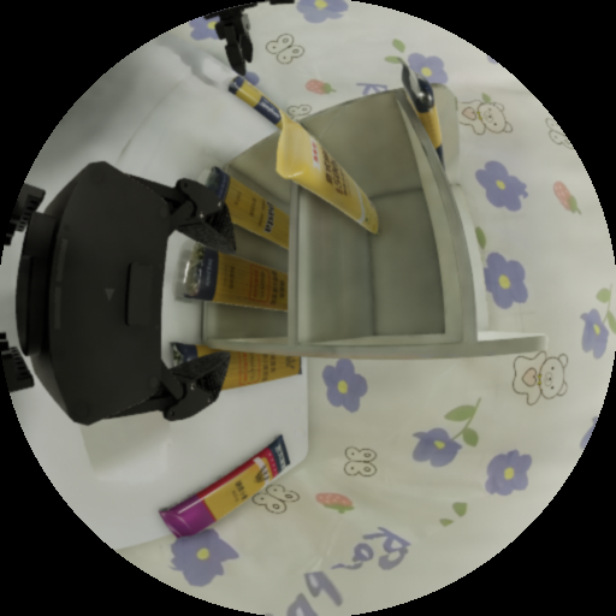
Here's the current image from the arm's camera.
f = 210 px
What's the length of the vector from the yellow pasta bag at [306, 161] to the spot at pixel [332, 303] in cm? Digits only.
16.5
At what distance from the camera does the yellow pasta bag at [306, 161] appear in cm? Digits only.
17.8
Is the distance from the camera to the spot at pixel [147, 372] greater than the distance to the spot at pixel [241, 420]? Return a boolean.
False
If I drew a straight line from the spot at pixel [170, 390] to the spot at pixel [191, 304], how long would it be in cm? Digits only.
21.6
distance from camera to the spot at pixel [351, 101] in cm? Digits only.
19.0
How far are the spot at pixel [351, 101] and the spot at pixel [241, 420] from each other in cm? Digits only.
53.0
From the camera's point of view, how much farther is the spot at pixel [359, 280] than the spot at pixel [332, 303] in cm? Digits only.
8.9
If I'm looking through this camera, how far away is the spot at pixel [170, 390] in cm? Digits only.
9.0
